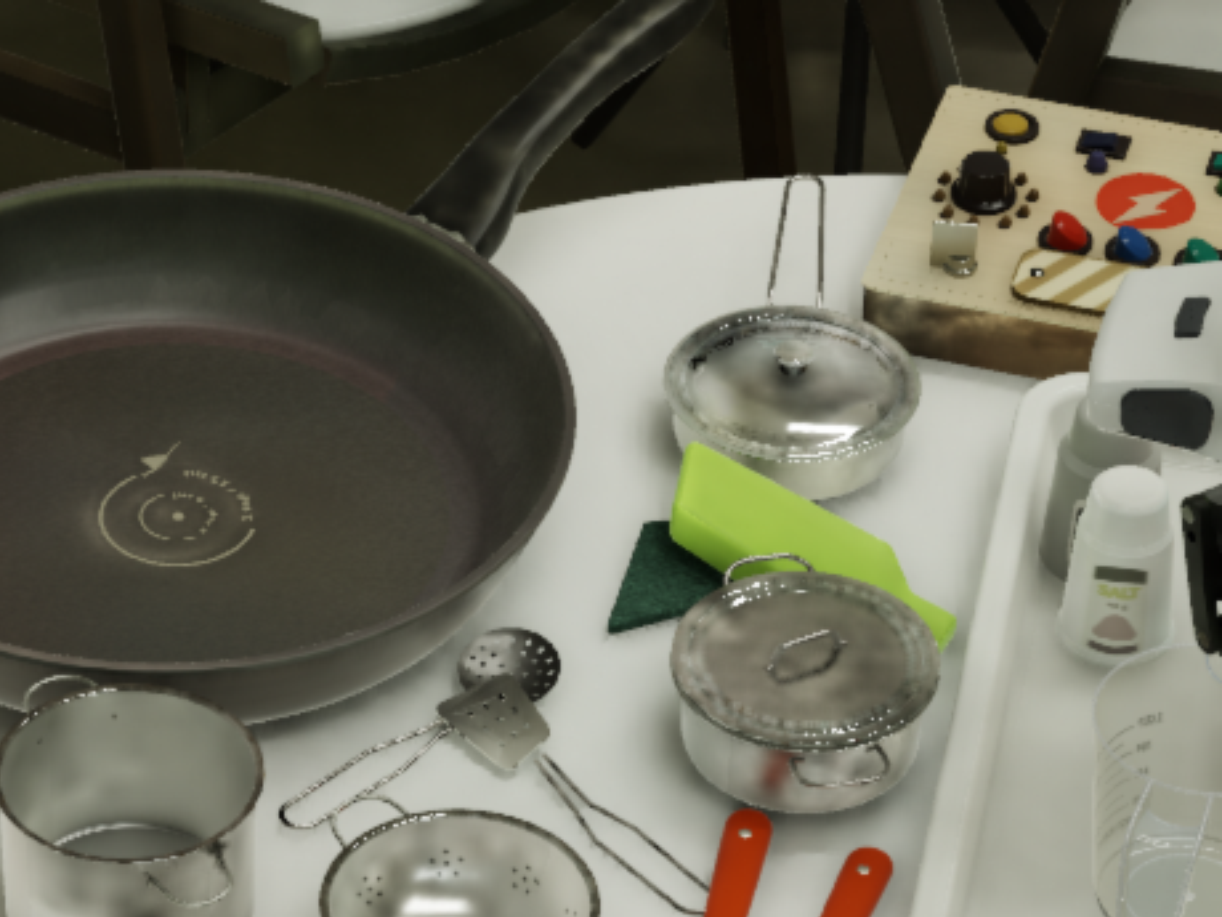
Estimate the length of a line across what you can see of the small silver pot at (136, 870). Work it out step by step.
True span: about 9.0 cm
Edge pixels: (0, 819), (254, 839)
Span in pixels = sqrt((254 - 0)^2 + (839 - 819)^2) = 255 px
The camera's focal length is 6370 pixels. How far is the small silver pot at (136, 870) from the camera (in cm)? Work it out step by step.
Depth = focal length * true span / span in pixels = 6370 * 9.0 / 255 = 224.8 cm
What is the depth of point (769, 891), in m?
2.311
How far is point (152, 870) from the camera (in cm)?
223.6
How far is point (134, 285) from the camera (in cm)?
256.5
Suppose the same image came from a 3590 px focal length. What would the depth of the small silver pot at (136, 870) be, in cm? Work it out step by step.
Depth = focal length * true span / span in pixels = 3590 * 9.0 / 255 = 126.7 cm
